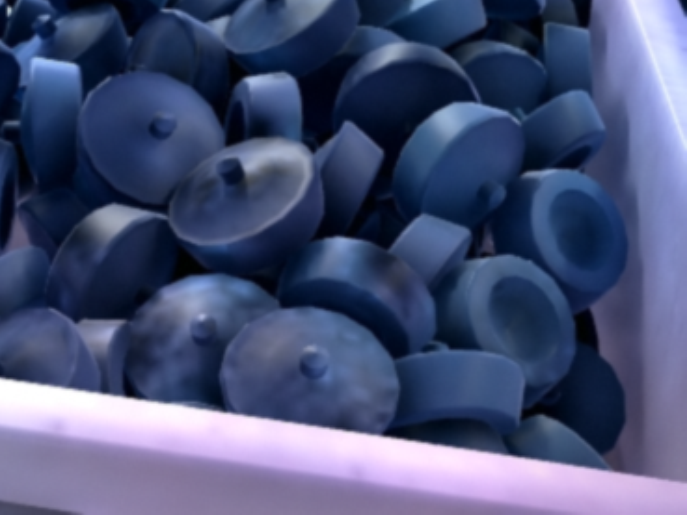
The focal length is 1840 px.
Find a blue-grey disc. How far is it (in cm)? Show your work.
Location: (272, 216)
Endpoints: (196, 260), (307, 149)
Size in pixels = √((307 - 196)² + (260 - 149)²) = 157 px
True size ≈ 2.8 cm
Distance = focal length · true size / size in pixels = 1840 · 2.8 / 157 = 32.8 cm
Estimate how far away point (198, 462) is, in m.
0.239
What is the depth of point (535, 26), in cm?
41.0
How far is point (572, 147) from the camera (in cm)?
36.4
